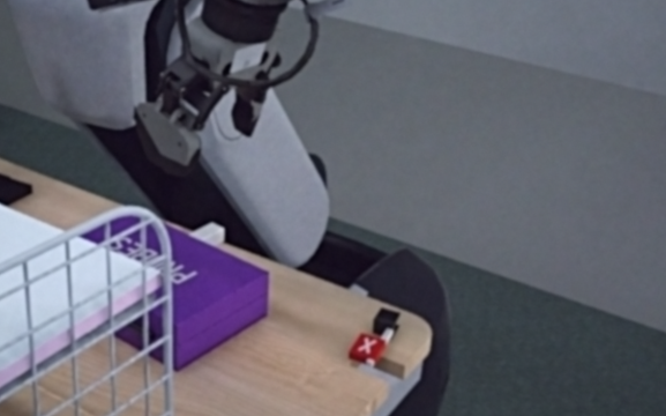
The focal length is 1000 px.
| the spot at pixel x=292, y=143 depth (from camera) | 130.1 centimetres |
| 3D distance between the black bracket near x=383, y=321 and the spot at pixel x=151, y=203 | 66.3 centimetres |
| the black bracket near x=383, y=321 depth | 84.2 centimetres |
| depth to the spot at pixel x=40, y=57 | 106.8 centimetres |
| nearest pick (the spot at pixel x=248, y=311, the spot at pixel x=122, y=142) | the spot at pixel x=248, y=311 |
